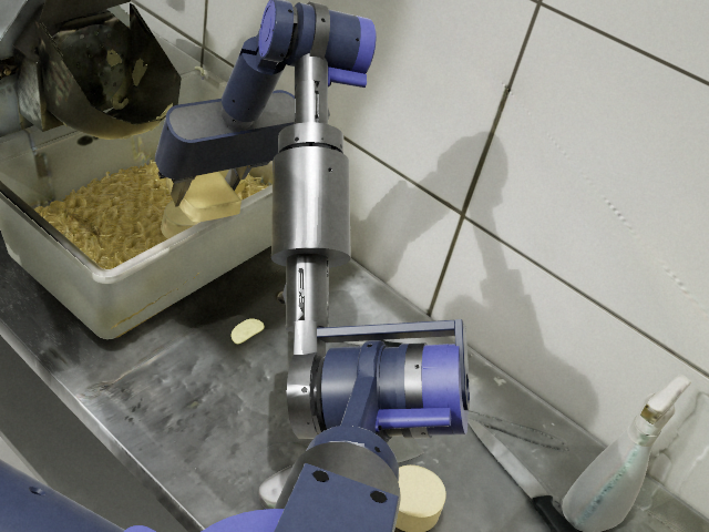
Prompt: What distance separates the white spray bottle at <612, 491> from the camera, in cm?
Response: 93.5

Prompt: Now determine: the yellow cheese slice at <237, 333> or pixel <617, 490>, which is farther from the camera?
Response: yellow cheese slice at <237, 333>

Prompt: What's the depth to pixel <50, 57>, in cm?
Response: 100.0

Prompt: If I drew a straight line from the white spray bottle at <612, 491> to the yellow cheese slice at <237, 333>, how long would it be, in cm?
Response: 55.4

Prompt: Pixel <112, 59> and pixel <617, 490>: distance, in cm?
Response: 88.9

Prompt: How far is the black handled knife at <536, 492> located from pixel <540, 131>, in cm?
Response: 46.8

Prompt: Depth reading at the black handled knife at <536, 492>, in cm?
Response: 101.8

